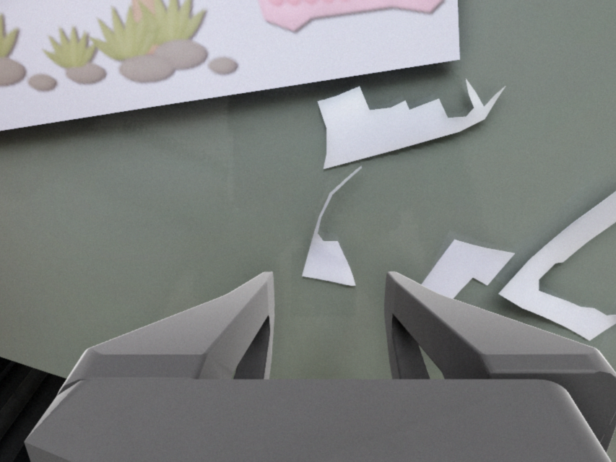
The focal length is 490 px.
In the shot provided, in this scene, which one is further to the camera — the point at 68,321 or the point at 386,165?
the point at 68,321

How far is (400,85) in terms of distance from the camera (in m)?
0.144

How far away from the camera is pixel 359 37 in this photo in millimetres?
134

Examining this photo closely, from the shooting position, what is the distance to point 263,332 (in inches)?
5.30

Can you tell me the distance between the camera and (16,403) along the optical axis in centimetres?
43.3

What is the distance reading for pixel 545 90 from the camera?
143 millimetres

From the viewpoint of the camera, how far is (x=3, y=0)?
5.20 inches

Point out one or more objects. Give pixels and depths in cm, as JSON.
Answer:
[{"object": "white paper scrap", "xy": [560, 247], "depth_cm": 16.2}, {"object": "hooked paper scrap", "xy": [479, 261], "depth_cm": 16.6}, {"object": "notched paper scrap", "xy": [357, 139], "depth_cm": 14.9}]

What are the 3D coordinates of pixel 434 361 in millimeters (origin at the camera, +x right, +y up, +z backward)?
(24, -25, -94)

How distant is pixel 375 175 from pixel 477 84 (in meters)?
0.040

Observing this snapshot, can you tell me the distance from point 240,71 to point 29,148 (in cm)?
7.2

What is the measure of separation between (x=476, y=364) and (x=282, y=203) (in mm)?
99

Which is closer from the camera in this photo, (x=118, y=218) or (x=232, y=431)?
(x=232, y=431)

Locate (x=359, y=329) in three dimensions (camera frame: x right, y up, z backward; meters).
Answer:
(0.019, -0.036, -0.182)

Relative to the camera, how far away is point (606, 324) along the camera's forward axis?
0.178m

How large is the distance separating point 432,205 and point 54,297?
5.35 inches

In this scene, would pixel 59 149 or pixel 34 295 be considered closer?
pixel 59 149

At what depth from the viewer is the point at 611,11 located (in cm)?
13.4
